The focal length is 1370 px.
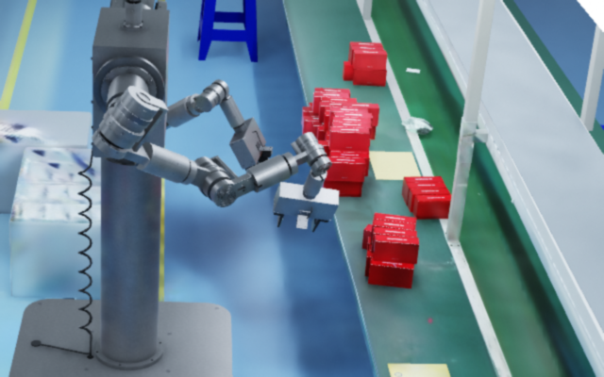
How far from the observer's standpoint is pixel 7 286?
4841 mm

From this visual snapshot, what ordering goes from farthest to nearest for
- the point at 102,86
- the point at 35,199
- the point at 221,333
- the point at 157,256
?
the point at 35,199
the point at 221,333
the point at 157,256
the point at 102,86

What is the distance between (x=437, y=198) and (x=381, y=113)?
805 millimetres

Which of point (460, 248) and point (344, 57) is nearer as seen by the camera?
point (460, 248)

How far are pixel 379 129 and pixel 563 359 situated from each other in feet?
4.795

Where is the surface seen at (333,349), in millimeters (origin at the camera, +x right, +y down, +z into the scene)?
(107, 543, 4621)

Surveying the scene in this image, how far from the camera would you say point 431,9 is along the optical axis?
4831mm

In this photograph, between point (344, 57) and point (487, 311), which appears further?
point (344, 57)

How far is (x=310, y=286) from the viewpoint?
4989 mm

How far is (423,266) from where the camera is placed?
3942 millimetres

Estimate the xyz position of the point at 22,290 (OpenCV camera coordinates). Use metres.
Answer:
(-0.975, 0.357, 4.770)

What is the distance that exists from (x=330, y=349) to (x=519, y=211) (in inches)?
49.22

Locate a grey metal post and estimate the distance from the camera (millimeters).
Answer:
(475,90), 3875 millimeters

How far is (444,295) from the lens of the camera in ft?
12.471

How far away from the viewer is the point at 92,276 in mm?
4770

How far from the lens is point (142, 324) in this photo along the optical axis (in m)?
3.661

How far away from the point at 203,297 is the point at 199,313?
0.892m

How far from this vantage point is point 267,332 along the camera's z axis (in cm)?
468.9

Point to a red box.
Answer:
(393, 231)
